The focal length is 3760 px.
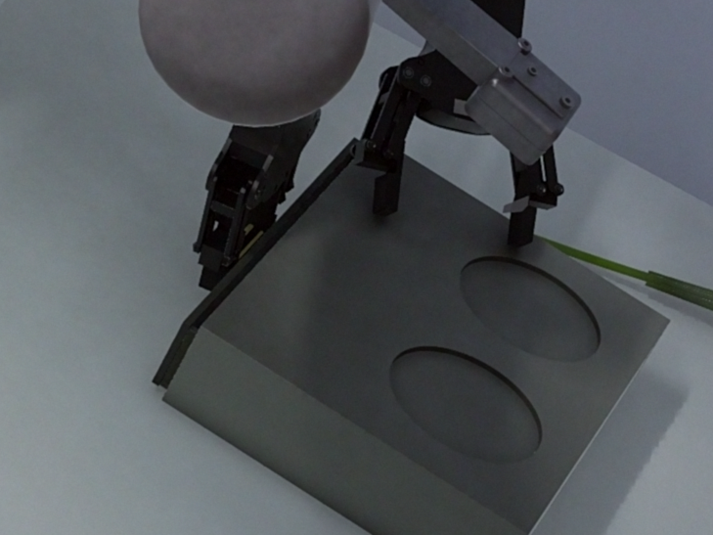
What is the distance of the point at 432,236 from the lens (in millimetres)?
1905

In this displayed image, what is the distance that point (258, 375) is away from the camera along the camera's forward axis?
69.12 inches

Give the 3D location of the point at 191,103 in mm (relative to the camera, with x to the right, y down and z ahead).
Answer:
(-62, -62, 1415)

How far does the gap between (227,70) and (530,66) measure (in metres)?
0.39

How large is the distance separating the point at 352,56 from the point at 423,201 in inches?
20.82

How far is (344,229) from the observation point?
1.88 metres

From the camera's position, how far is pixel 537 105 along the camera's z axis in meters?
1.76

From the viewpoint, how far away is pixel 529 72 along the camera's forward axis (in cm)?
176.6

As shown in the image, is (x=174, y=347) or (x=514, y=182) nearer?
(x=174, y=347)

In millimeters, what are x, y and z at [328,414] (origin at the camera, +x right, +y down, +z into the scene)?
(-13, 68, 1751)

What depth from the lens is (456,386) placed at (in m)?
1.81

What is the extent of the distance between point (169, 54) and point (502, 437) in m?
0.45

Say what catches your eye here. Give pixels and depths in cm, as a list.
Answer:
- dark grey box [488, 358]: 184.0 cm
- green artificial leaf sprig [655, 283]: 203.8 cm

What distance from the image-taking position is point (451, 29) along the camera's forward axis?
175.4 centimetres

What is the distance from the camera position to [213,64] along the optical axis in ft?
4.59

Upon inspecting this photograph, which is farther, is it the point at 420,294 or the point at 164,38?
the point at 420,294

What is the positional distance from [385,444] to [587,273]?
0.24 meters

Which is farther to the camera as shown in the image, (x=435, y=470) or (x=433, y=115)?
(x=433, y=115)
